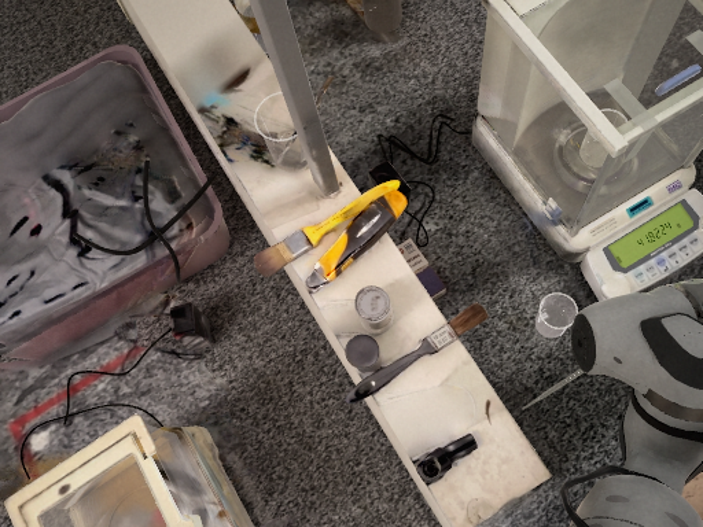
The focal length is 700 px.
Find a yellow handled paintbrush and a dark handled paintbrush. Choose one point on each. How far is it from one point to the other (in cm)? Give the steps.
Yellow handled paintbrush: pixel (272, 255), depth ≈ 85.1 cm
Dark handled paintbrush: pixel (441, 342), depth ≈ 79.4 cm
Offset in the image plane ≈ 22.0 cm
Depth offset = 85.1 - 79.4 = 5.7 cm
Straight-line distance = sqrt(offset in the image plane^2 + depth offset^2) = sqrt(22.0^2 + 5.7^2) = 22.7 cm
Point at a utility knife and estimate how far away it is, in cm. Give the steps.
Pixel: (349, 249)
Edge pixels: (307, 288), (402, 193)
Span in pixels = sqrt((402 - 307)^2 + (288 - 193)^2) = 134 px
Physical span ≈ 16.0 cm
Distance from the camera = focal length * physical span / span in pixels = 700 * 16.0 / 134 = 83.6 cm
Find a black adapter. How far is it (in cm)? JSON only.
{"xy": [187, 332], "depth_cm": 99.9}
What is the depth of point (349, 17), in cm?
125.5
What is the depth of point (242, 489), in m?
1.000
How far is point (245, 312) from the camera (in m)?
1.089
